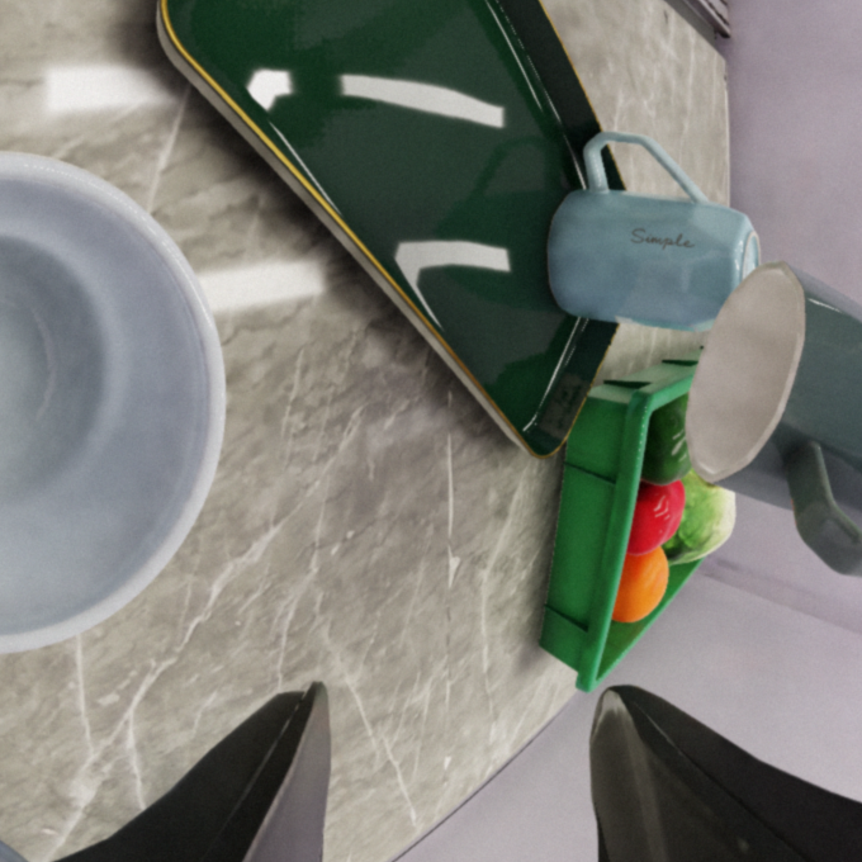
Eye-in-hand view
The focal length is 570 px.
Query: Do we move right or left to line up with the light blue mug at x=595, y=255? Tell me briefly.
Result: That's right.
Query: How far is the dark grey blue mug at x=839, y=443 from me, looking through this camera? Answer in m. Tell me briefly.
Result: 0.136 meters from the camera.
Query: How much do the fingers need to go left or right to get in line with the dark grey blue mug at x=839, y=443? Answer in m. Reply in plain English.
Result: Roughly 0.125 meters right for the dark grey blue mug at x=839, y=443.
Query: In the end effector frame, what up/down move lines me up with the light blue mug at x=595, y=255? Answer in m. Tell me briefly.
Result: Roughly 0.159 meters up.
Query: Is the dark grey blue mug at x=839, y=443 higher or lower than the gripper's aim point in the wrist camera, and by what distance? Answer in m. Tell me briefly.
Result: Moving 0.048 meters up aligns it.
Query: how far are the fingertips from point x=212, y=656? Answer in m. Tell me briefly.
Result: Around 0.193 meters, I'd say.
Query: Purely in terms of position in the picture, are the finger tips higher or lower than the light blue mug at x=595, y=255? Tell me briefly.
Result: In the picture, the finger tips appear lower than the light blue mug at x=595, y=255.
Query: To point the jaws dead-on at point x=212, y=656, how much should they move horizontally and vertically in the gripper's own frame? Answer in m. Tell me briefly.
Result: You'd move 0.090 meters left and 0.040 meters down.
